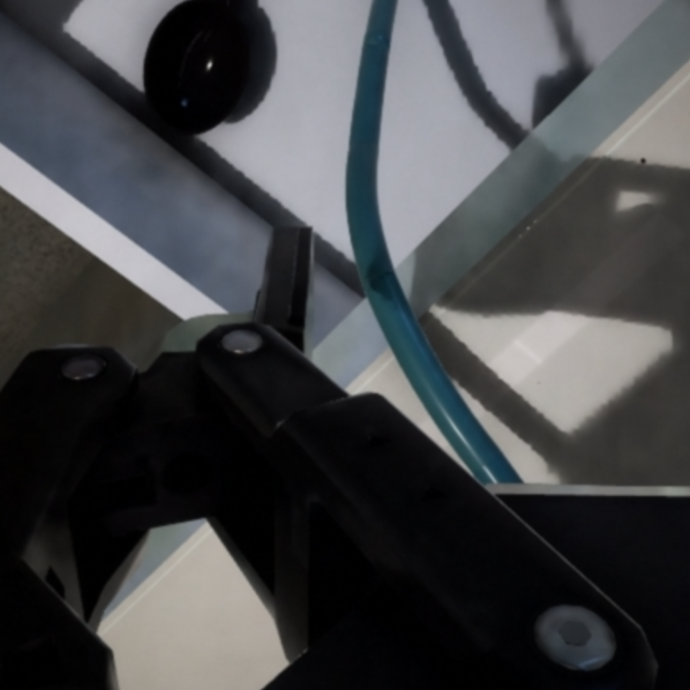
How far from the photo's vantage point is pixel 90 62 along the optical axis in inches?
14.38

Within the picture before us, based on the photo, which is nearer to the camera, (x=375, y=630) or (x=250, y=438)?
(x=375, y=630)

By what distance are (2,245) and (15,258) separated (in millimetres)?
21

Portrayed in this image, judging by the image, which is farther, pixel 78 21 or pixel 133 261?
pixel 78 21

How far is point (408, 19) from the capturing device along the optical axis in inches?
14.07

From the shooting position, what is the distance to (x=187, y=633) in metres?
0.283

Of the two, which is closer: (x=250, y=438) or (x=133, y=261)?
(x=250, y=438)

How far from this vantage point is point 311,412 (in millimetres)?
94

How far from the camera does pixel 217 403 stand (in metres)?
0.110

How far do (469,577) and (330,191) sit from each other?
12.87 inches

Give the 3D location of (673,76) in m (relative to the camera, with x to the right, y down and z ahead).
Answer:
(0.070, -0.057, 0.202)

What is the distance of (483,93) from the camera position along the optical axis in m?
0.371

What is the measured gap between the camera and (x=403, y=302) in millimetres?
222

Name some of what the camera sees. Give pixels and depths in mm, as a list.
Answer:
- black measuring scoop [180,95]: 363 mm
- blue cable [482,455]: 215 mm

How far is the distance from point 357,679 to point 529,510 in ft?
0.089

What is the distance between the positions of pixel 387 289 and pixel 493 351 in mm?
33

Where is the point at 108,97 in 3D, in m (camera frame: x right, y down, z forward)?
(-0.093, -0.097, 0.372)

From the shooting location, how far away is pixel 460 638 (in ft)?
0.239
